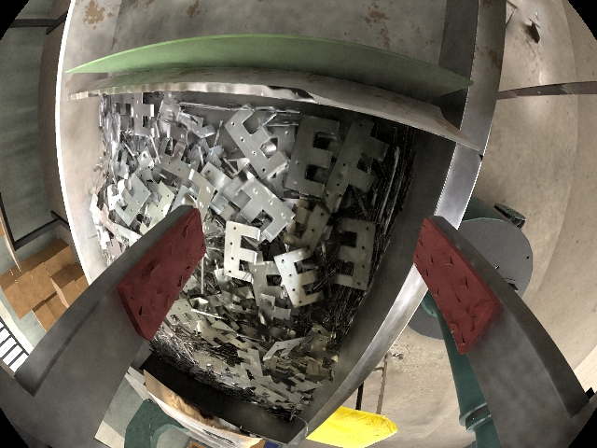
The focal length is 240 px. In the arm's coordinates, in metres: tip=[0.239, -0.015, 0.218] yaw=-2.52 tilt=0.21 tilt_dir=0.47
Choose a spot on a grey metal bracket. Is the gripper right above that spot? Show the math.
Grey metal bracket: pixel (251, 255)
Where the gripper would land: (351, 151)
Gap right in the picture ≈ -0.128 m
Gap up in the picture ≈ -0.154 m
Picture right, in the arm's axes = (cos(yaw), sin(yaw)) = (cos(-2.52), sin(-2.52)) = (-0.813, -0.582)
Picture up, in the arm's axes = (-sin(yaw), cos(yaw)) = (0.582, -0.813)
Move = gap right * picture right + gap up * picture up = -0.128 * (-0.813, -0.582) + (-0.154) * (0.582, -0.813) = (0.014, 0.200) m
Target = tip + move = (0.239, -0.015) + (0.014, 0.200) = (0.253, 0.185) m
Distance to move = sqrt(0.014^2 + 0.200^2) = 0.200 m
Lined up (within 0.02 m)? 0.200 >= 0.02, so no
